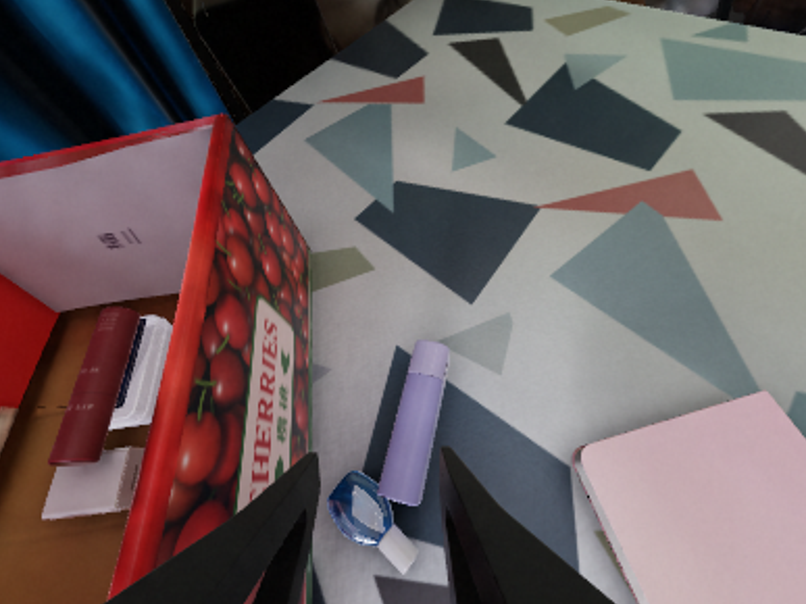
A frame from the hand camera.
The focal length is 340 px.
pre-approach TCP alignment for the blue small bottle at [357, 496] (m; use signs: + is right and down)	[-0.02, +0.08]
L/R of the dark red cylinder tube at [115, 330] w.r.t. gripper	left
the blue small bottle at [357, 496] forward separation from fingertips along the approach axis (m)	0.06
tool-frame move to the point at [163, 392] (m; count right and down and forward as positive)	[-0.07, -0.02, +0.01]
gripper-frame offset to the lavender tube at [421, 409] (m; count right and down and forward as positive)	[+0.02, +0.03, +0.07]
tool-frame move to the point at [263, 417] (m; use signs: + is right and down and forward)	[-0.06, +0.02, +0.05]
